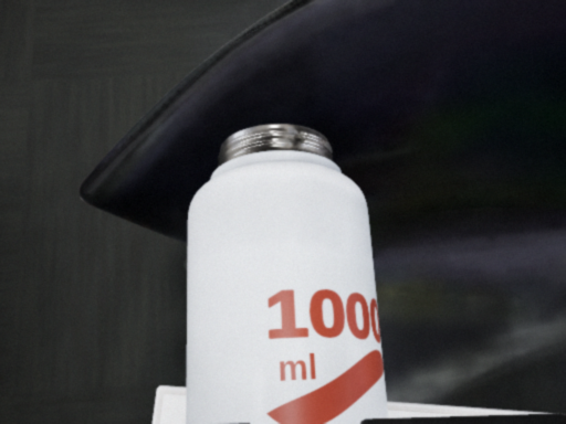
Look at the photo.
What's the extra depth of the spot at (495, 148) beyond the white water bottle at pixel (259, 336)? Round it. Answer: 26 cm.
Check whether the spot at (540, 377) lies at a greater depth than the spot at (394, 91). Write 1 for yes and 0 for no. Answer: 1
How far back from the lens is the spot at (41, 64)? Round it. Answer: 123 cm.
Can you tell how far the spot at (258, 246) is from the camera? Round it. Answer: 25 cm.
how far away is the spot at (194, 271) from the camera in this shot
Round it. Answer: 27 cm.
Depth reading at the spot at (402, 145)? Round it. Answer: 48 cm.
